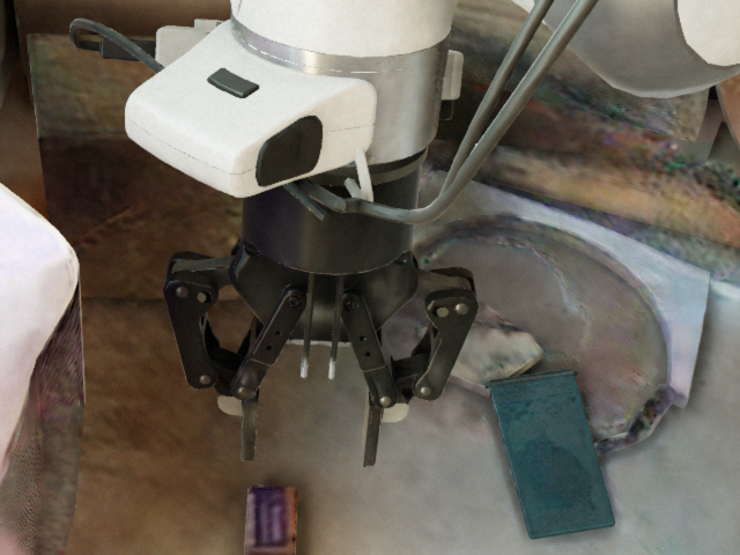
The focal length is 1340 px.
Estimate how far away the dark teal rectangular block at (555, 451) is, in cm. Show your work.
Actual span ≈ 4.8 cm
Opposite edges: (510, 463), (593, 442)
Span in pixels = √((593 - 510)² + (463 - 442)²) = 86 px
Depth = focal length · actual span / span in pixels = 1340 · 4.8 / 86 = 74.8 cm
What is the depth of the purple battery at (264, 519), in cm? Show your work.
Actual span ≈ 2.5 cm
Opposite edges: (246, 519), (295, 521)
Span in pixels = √((295 - 246)² + (521 - 519)²) = 49 px
Depth = focal length · actual span / span in pixels = 1340 · 2.5 / 49 = 68.4 cm
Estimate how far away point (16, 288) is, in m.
0.40
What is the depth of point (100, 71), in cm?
73.7
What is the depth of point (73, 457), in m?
0.48
